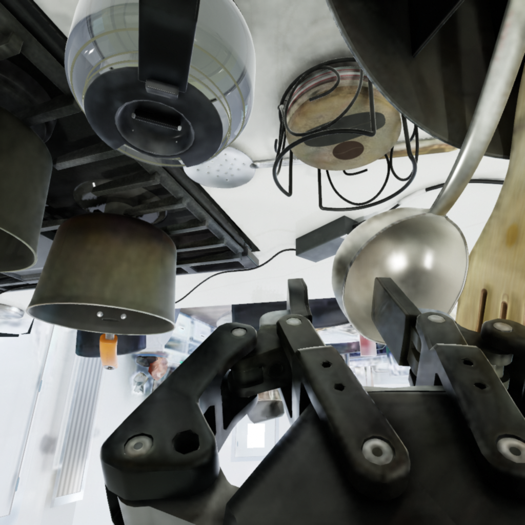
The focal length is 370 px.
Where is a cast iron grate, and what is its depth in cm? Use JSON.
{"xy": [203, 221], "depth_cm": 52.4}
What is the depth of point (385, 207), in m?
0.52
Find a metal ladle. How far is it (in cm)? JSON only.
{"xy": [388, 250], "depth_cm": 21.4}
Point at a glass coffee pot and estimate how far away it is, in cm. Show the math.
Pixel: (200, 59)
Edge pixels: (68, 83), (254, 83)
Apparent size = 254 − 68 = 186 px
Actual size ≈ 12.0 cm
Distance = focal length × actual size / apparent size = 370 × 12.0 / 186 = 23.9 cm
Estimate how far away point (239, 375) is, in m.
0.12
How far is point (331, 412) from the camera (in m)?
0.08
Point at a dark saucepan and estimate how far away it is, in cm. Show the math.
Pixel: (115, 291)
Edge pixels: (45, 263), (174, 314)
Apparent size = √((174 − 45)² + (314 − 263)²) = 139 px
Actual size ≈ 17.3 cm
Distance = focal length × actual size / apparent size = 370 × 17.3 / 139 = 46.1 cm
